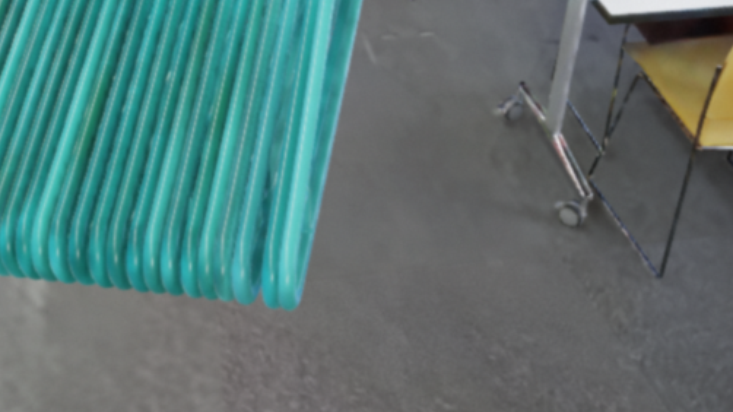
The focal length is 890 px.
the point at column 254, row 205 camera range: 423 millimeters
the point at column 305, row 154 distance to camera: 436 millimeters
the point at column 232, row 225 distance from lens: 419 millimeters
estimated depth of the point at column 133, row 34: 468 millimeters
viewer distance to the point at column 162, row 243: 417 millimeters
